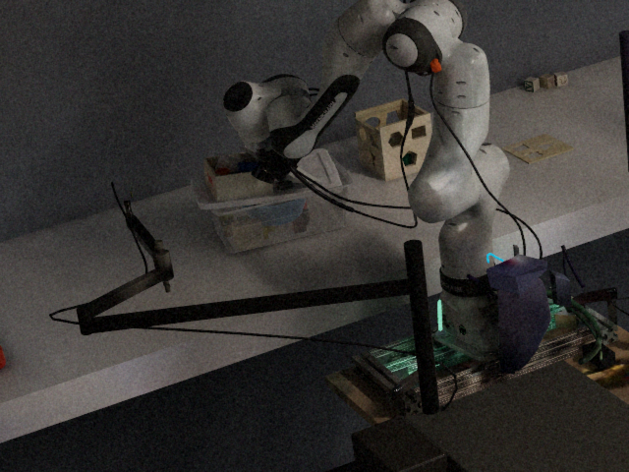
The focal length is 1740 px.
Along the camera's viewing axis, the clear plastic storage bin near (300, 207) is three hundred ninety-seven centimetres out.
Along the camera's viewing axis, the open wooden box near (223, 191) is three hundred ninety-three centimetres out.
Along the camera's viewing axis, the wooden shape lid near (560, 147) is four hundred twenty-eight centimetres out.
Along the camera's viewing axis, the spot at pixel (23, 175) is four hundred sixteen centimetres out.
Along the camera's viewing axis, the spot at pixel (441, 353) is three hundred sixty-two centimetres out.
Along the camera's viewing axis, the spot at pixel (358, 157) is four hundred thirty-nine centimetres out.
